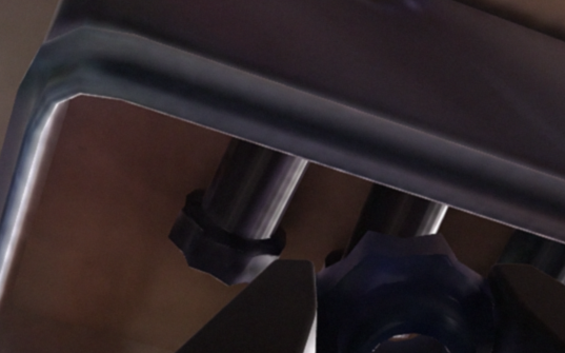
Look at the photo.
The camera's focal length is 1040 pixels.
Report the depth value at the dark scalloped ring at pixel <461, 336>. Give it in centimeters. 9.5 cm
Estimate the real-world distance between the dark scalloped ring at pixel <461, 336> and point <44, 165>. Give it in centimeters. 10.3 cm
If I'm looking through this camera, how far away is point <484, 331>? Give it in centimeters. 10.2 cm
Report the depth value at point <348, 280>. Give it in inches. 3.9 in
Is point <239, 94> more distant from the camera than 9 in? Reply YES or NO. NO
